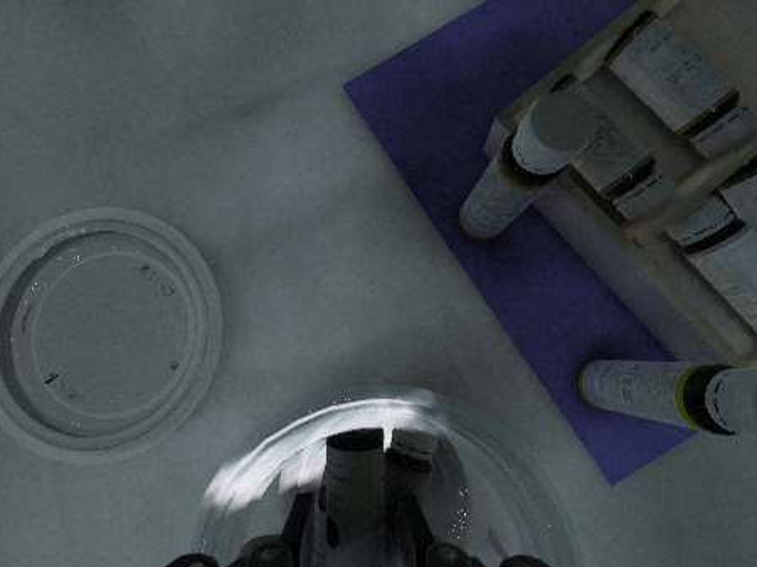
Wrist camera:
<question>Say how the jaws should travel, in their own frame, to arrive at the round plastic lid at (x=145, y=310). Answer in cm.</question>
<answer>You'd move 11.5cm to the left, 8.9cm up and 4.2cm forward.</answer>
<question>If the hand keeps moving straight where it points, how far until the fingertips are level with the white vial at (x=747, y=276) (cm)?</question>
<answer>Still 1.1cm.</answer>
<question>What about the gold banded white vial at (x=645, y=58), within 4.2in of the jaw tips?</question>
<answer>No</answer>
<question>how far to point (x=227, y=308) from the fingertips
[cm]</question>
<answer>That's about 12.2cm.</answer>
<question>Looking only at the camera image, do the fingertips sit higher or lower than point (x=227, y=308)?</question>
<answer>In the camera image, the fingertips appear lower than point (x=227, y=308).</answer>
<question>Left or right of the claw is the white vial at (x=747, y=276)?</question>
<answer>Going by the photo, right.</answer>
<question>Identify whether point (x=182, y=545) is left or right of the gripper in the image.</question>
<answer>Should be left.</answer>
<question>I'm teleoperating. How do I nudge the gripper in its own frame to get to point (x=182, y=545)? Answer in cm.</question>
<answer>Measured from the fingertips in the gripper's frame, point (x=182, y=545) lies 9.0cm to the left, 3.5cm down and 3.9cm forward.</answer>
